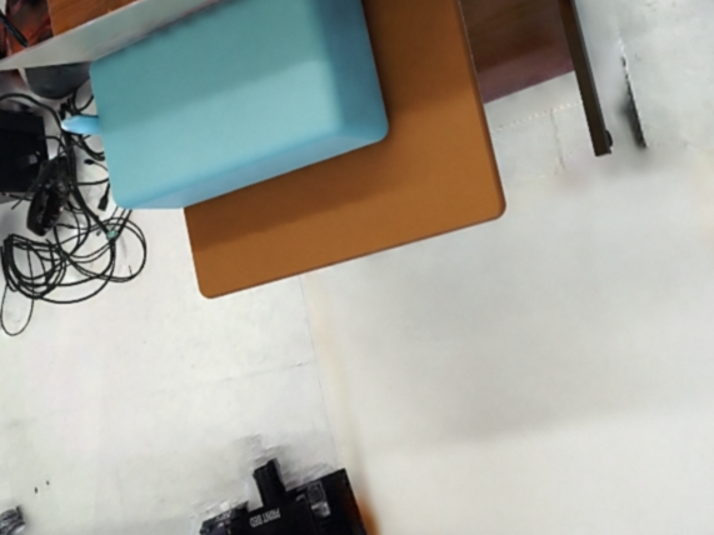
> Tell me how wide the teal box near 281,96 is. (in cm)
24 centimetres.
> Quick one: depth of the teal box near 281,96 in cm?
124 centimetres.
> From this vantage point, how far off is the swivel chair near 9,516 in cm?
254 centimetres.
